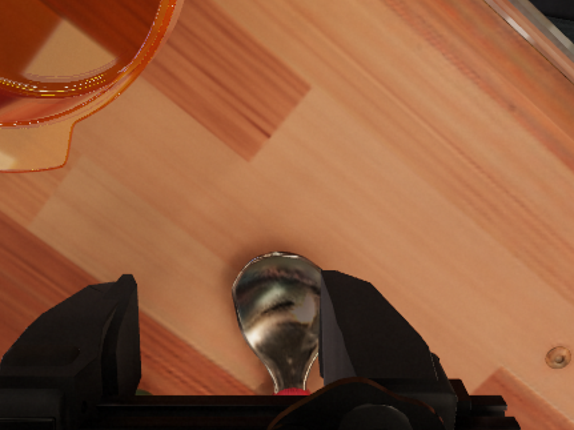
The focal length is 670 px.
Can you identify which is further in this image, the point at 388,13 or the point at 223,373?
the point at 223,373

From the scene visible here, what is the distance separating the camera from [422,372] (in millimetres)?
107

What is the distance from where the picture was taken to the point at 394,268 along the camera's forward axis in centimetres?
21.2

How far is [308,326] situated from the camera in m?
0.215

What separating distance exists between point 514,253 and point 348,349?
11.5 cm

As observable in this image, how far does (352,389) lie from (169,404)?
0.035 metres

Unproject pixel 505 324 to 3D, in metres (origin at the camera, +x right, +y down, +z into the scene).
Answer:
(0.070, 0.035, 0.219)

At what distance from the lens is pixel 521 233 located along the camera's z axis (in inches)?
8.24

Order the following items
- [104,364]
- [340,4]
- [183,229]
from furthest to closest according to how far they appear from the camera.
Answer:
1. [183,229]
2. [340,4]
3. [104,364]

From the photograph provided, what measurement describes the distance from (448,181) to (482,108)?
23 millimetres

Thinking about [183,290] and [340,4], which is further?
[183,290]

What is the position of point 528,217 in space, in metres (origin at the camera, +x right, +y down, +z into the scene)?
(0.073, 0.001, 0.208)

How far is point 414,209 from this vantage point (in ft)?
0.677

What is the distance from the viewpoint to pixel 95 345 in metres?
0.116

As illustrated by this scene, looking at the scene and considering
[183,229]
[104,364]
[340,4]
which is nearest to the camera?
[104,364]

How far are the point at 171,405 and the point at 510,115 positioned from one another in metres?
0.134

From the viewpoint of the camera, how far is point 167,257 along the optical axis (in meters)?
0.210

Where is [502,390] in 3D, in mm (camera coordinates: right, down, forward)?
(72, 59, 227)

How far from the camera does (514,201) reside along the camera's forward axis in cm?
20.6

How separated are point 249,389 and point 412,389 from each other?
0.424 feet

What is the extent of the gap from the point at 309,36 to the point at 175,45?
3.8cm

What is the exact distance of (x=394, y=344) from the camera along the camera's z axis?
11.6 cm
